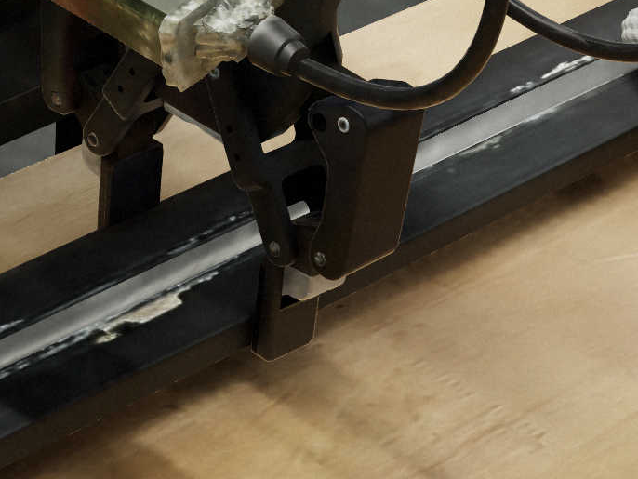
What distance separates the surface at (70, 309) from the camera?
Seen from the camera, the surface at (70, 309) lies at a depth of 933 millimetres.
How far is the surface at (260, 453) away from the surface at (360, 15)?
Between the surface at (260, 453) and the surface at (360, 15), the distance is 1860 millimetres.
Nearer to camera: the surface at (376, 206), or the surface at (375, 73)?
The nearer to the camera, of the surface at (376, 206) and the surface at (375, 73), is the surface at (376, 206).
